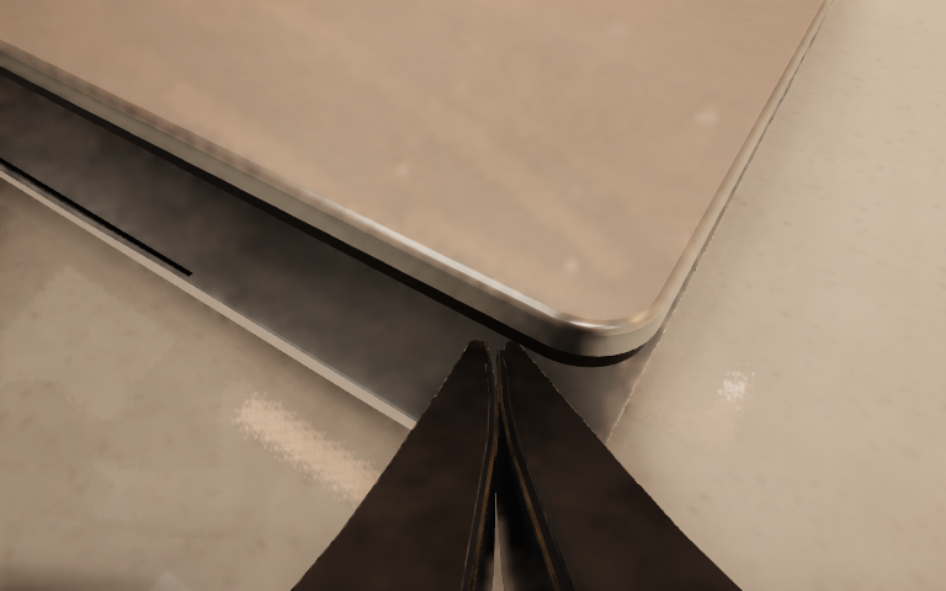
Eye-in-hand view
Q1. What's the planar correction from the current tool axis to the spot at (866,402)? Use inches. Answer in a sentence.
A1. In gripper coordinates, pointing the fingers straight at the spot at (866,402) calls for a shift of 2.9 inches to the right and 0.8 inches down.

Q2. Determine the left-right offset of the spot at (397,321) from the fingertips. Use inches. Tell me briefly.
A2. For the spot at (397,321): 0.7 inches to the left.

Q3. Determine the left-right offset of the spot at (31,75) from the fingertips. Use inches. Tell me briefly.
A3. For the spot at (31,75): 2.8 inches to the left.

